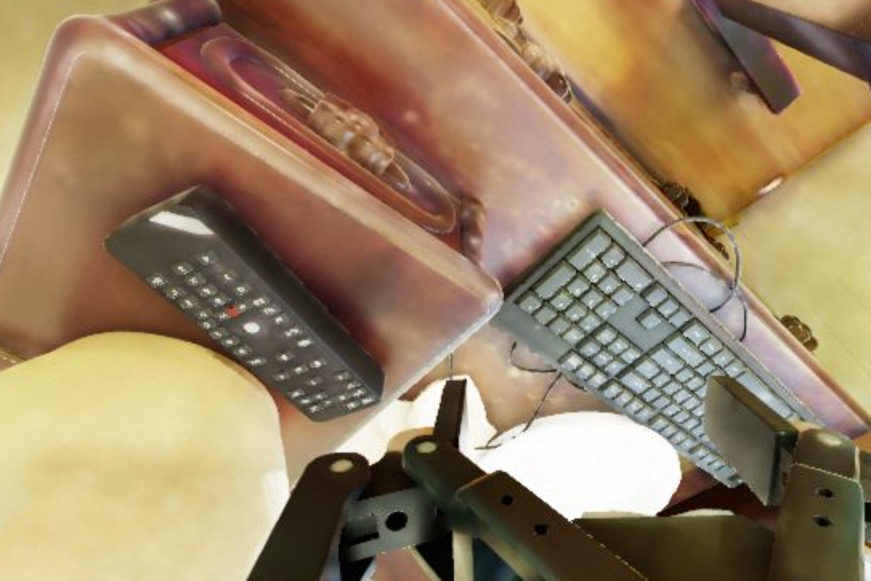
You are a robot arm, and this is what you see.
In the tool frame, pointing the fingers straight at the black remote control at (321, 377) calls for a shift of 0.132m left and 0.044m down.
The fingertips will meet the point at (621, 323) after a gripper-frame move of 0.091m right, 0.061m down and 0.259m forward.
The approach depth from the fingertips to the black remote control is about 0.108m.
